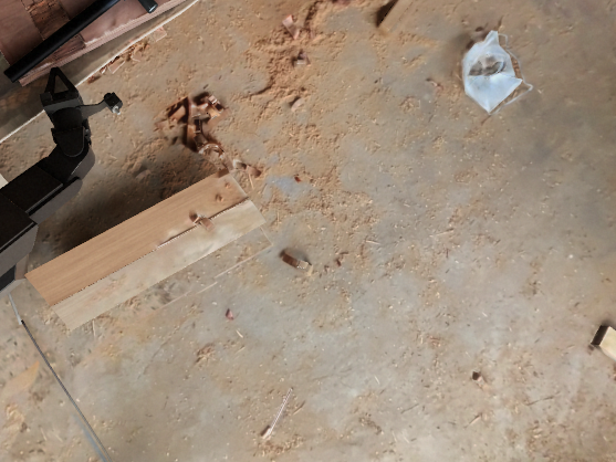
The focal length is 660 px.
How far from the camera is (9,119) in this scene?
1253 mm

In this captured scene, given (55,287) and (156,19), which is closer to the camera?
(156,19)

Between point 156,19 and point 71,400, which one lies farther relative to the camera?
point 71,400

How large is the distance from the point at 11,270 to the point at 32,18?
52.8 cm

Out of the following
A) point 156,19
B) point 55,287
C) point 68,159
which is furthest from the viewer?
point 55,287

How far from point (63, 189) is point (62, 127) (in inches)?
4.88

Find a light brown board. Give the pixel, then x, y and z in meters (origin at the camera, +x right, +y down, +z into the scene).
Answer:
[126,242], at (-0.451, 0.029, 1.609)

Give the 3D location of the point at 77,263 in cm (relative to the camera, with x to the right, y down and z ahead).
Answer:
(-56.3, 7.9, 157.3)

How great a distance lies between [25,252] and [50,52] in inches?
15.14

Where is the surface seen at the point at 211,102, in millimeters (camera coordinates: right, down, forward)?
(-262, -343, 1783)

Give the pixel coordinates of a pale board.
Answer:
(115, 287)

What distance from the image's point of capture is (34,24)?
4.084 feet

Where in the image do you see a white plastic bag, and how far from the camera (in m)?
(489, 60), 2.013 m

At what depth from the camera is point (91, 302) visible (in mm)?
1576

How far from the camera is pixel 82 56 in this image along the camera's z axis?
1.298 meters

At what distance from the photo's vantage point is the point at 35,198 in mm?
1118

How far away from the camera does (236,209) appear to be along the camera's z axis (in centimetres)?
169.0

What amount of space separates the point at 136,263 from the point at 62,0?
0.632m

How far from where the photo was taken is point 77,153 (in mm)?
1183

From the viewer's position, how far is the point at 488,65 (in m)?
2.024
